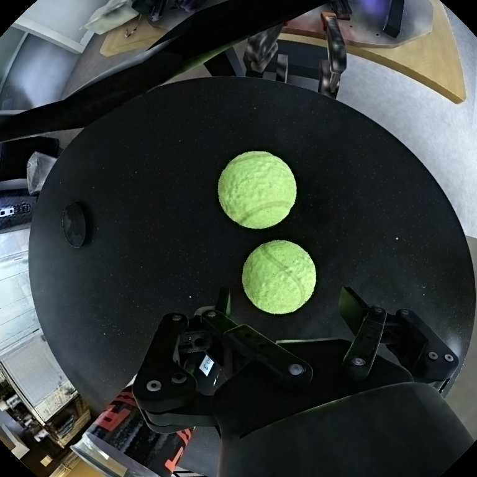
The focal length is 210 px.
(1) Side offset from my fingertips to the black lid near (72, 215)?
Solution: Something like 31.6 cm left.
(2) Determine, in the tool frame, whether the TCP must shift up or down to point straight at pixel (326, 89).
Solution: To aim directly at pixel (326, 89), the end effector must shift, in its own frame, up.
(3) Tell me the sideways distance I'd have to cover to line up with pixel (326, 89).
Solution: 8.4 cm right.
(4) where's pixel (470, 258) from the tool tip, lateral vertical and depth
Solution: 27.2 cm right, 1.8 cm up and 1.3 cm forward from the fingertips.
